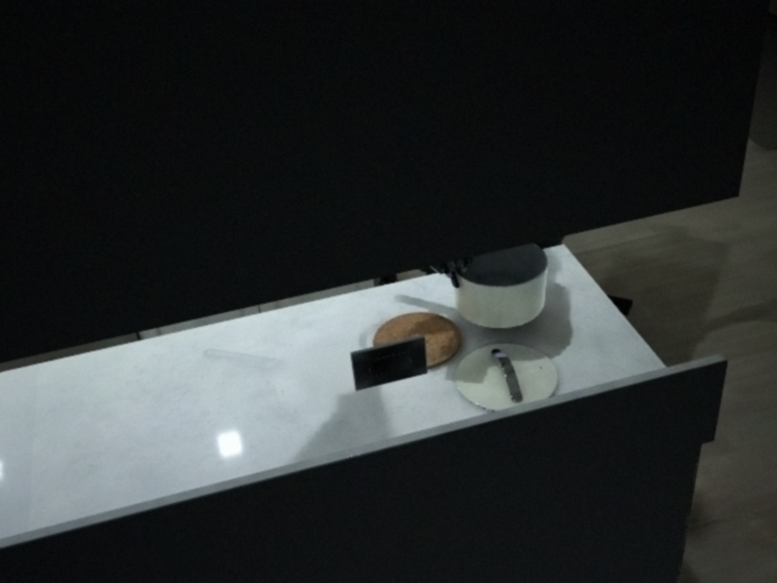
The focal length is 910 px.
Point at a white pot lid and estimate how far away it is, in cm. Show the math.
Location: (533, 377)
Endpoints: (457, 387), (552, 363)
Apparent size = √((552 − 457)² + (387 − 363)²) = 98 px
True size ≈ 20.1 cm
Depth = focal length × true size ÷ apparent size = 910 × 20.1 ÷ 98 = 186.6 cm
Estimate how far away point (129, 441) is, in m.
1.76
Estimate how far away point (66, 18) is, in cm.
98.0
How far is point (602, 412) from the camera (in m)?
1.56
